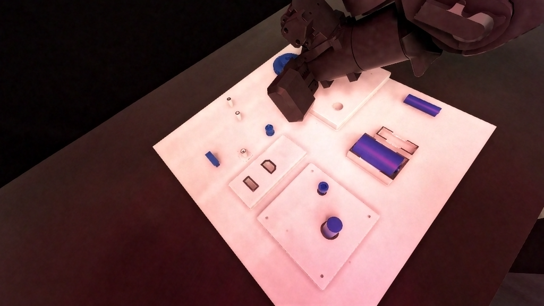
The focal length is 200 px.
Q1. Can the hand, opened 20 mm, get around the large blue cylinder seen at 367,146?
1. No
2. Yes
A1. 1

